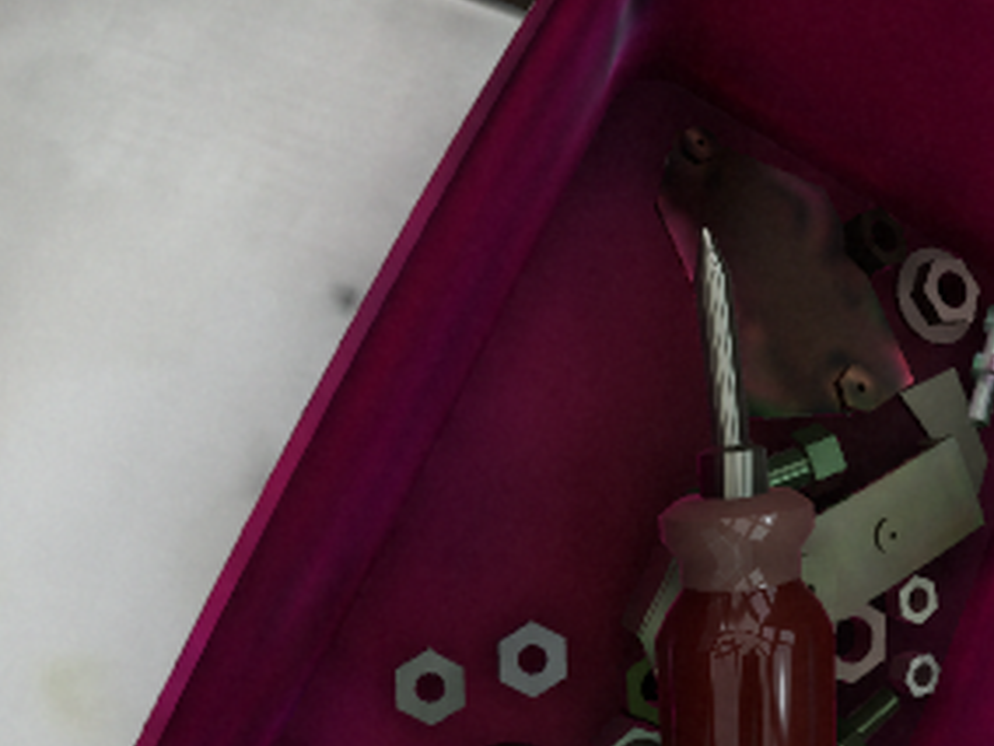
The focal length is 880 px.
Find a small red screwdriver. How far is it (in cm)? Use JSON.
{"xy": [726, 656], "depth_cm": 11.9}
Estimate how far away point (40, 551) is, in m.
0.15
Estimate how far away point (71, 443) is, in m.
0.15
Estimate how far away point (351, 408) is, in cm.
10.0
